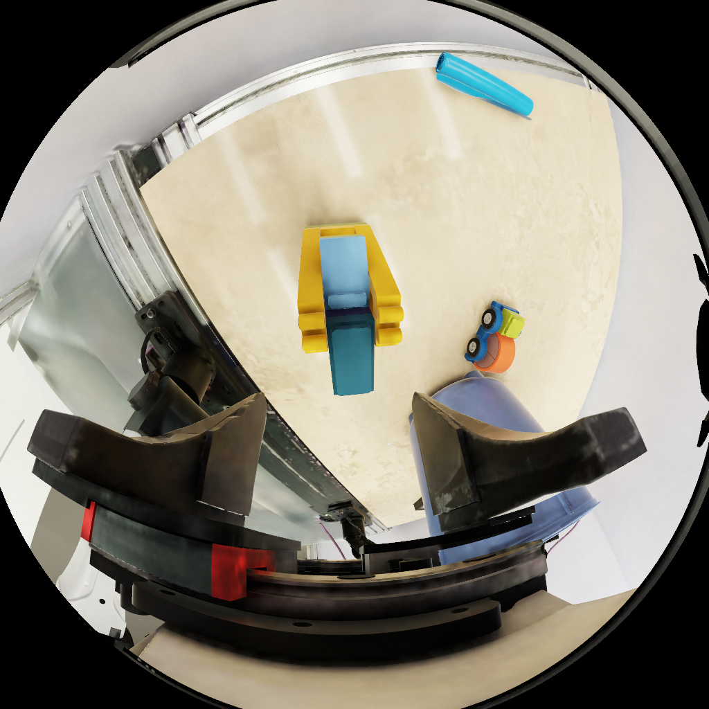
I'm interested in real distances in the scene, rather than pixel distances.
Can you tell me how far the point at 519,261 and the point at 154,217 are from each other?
462mm

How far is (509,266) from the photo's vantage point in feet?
0.97

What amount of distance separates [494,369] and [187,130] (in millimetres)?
484

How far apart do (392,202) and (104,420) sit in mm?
651

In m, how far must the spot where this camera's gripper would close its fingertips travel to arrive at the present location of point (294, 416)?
0.28

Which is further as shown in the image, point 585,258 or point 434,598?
point 585,258

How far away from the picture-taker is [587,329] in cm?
37.9

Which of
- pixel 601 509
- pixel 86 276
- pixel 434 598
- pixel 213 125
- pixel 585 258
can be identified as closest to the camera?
pixel 434 598

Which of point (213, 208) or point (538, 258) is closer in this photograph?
point (213, 208)

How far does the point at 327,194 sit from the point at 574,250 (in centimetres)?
37.6

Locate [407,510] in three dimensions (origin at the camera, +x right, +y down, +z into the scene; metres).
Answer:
(0.169, 0.497, 0.717)

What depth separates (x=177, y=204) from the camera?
8.08 inches

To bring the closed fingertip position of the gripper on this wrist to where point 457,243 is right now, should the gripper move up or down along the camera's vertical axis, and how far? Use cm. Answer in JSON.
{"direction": "up", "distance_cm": 15.3}

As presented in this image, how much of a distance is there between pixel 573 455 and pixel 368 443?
45.4cm

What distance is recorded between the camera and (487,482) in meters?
0.07

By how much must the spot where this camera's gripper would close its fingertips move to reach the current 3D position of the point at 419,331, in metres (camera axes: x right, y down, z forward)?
(0.096, -0.052, 0.195)

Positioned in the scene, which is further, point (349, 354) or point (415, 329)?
point (415, 329)

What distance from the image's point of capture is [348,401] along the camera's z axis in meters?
0.40

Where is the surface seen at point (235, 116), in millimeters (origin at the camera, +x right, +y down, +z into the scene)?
(-127, -253, 173)

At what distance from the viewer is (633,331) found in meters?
0.33

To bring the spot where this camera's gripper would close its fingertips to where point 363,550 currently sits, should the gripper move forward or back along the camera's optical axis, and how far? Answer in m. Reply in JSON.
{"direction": "back", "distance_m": 0.081}

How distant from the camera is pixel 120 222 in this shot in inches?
7.59

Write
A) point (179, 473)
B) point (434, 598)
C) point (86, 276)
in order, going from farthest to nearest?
point (86, 276) → point (179, 473) → point (434, 598)

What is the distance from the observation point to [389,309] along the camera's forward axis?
0.15m

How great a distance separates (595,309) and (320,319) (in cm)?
54.1

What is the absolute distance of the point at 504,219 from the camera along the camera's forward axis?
0.26m

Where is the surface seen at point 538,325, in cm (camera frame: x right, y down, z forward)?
(30.5, -4.9, 35.7)
